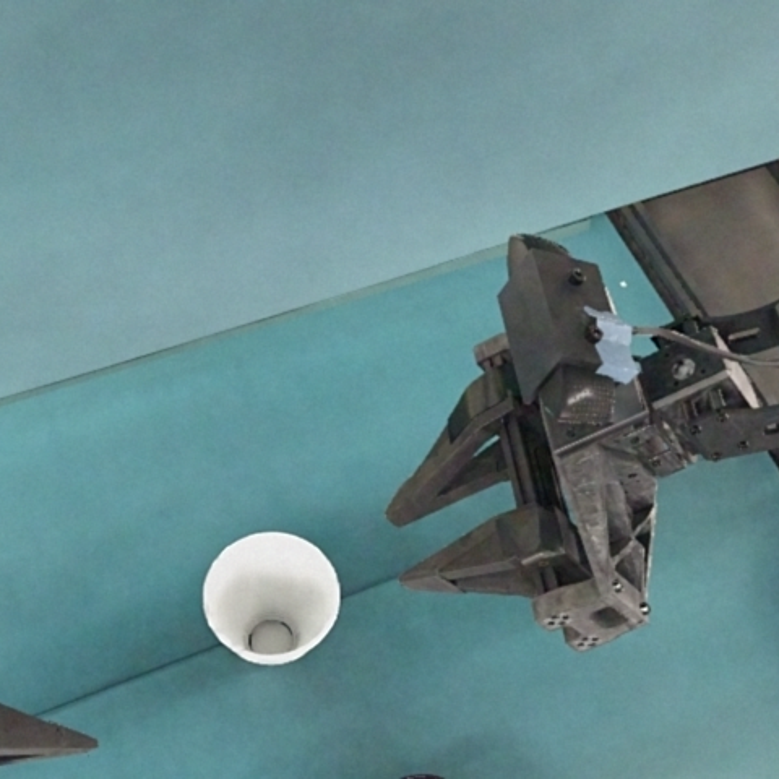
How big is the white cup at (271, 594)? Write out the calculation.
Physical size ~ 8.0 cm
Opposite edges: (224, 642), (317, 549)
Apparent size = sqrt((317 - 224)**2 + (642 - 549)**2) = 132 px
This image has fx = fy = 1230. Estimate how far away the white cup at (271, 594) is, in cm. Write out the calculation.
Distance = focal length * physical size / apparent size = 1230 * 8.0 / 132 = 74.5 cm
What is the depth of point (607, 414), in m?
0.46
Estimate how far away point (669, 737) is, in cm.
78.7
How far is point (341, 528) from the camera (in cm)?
85.0
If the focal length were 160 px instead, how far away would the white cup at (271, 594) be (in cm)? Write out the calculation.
Distance = focal length * physical size / apparent size = 160 * 8.0 / 132 = 9.7 cm
